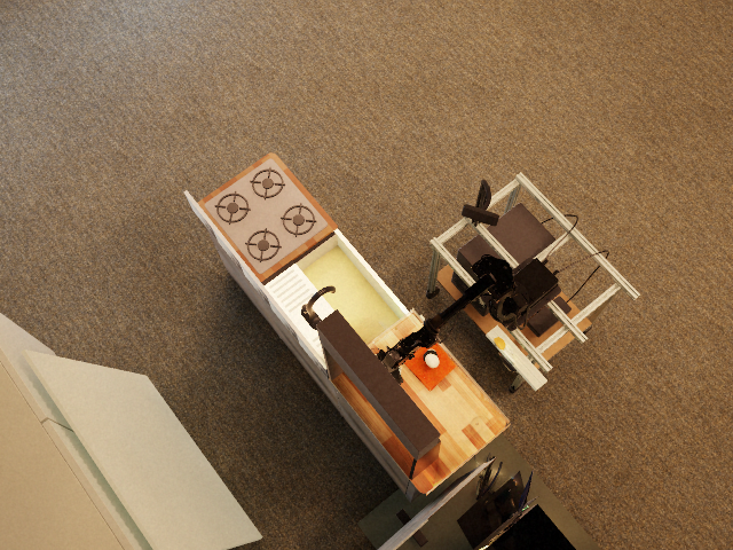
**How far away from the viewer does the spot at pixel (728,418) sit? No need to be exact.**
2.7 m

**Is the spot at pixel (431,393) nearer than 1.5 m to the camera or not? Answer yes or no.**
no

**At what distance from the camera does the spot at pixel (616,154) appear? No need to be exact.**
3.0 m

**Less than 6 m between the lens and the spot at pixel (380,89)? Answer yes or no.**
yes

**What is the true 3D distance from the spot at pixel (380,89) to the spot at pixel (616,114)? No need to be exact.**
0.9 m

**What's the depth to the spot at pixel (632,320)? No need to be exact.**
2.8 m

